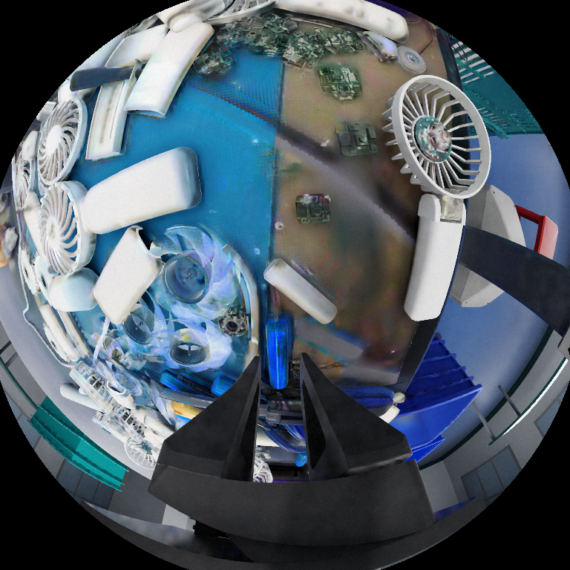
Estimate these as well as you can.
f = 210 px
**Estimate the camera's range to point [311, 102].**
Around 0.069 m

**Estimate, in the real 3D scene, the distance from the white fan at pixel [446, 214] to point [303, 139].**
Around 0.073 m

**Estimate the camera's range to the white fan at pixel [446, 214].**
Around 0.070 m

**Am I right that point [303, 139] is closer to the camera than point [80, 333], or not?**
Yes

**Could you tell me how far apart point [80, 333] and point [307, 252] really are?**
Around 0.212 m

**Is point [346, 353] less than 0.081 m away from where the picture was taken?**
No

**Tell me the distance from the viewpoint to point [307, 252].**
Around 0.101 m

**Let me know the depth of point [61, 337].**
Around 0.121 m

